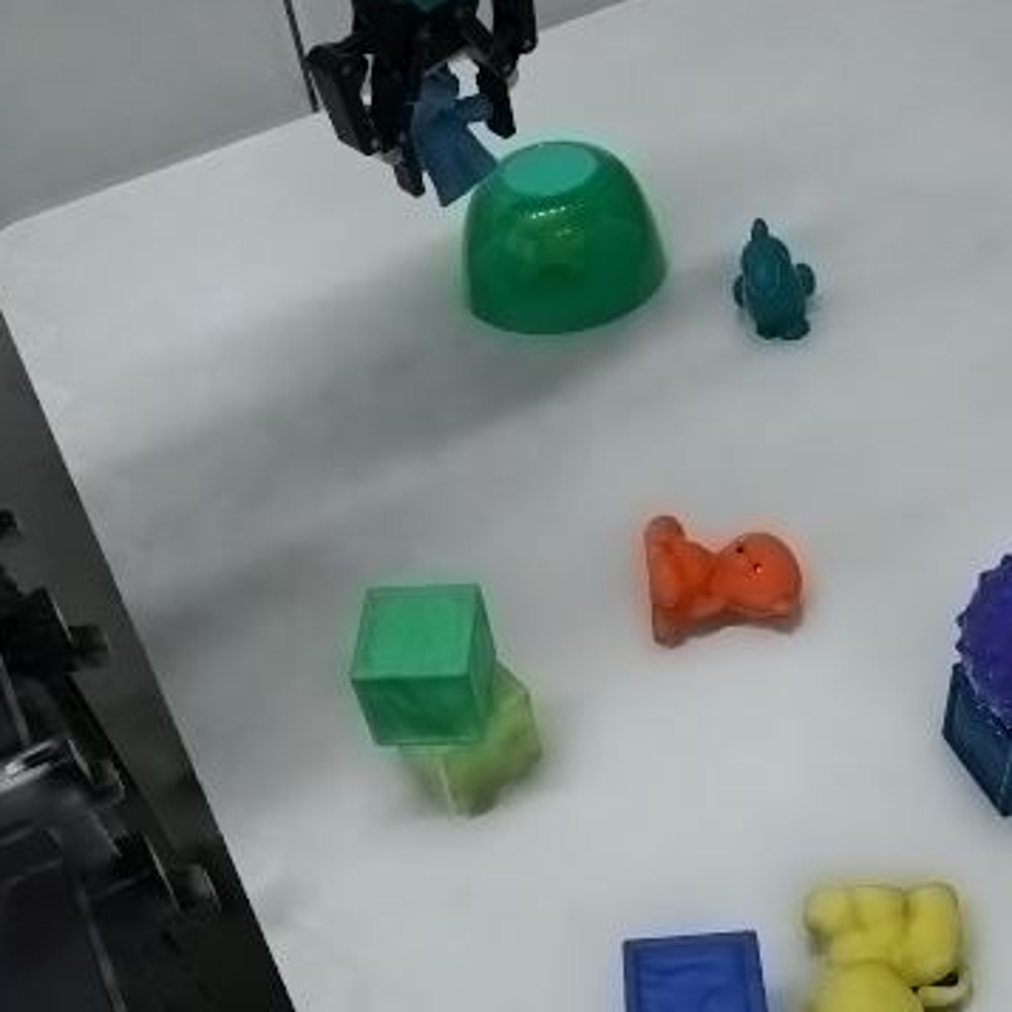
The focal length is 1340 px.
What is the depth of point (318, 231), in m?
1.05
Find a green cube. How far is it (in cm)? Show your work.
Pixel: (423, 659)
Edges: (422, 586), (422, 744)
Apparent size = 744 - 586 = 158 px
Physical size ≈ 7.3 cm
Distance = focal length · physical size / apparent size = 1340 · 7.3 / 158 = 61.9 cm
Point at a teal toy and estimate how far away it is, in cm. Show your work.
Pixel: (766, 284)
Edges: (740, 256), (810, 327)
Apparent size = √((810 - 740)² + (327 - 256)²) = 100 px
Physical size ≈ 6.8 cm
Distance = focal length · physical size / apparent size = 1340 · 6.8 / 100 = 91.1 cm
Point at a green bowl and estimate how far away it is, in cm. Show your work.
Pixel: (551, 199)
Edges: (462, 236), (660, 236)
Apparent size = 660 - 462 = 198 px
Physical size ≈ 13.6 cm
Distance = focal length · physical size / apparent size = 1340 · 13.6 / 198 = 92.0 cm
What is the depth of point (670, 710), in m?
0.69
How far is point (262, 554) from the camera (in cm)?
80.7
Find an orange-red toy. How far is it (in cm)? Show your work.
Pixel: (769, 562)
Edges: (649, 580), (799, 566)
Apparent size = √((799 - 649)² + (580 - 566)²) = 151 px
Physical size ≈ 8.1 cm
Distance = focal length · physical size / apparent size = 1340 · 8.1 / 151 = 71.9 cm
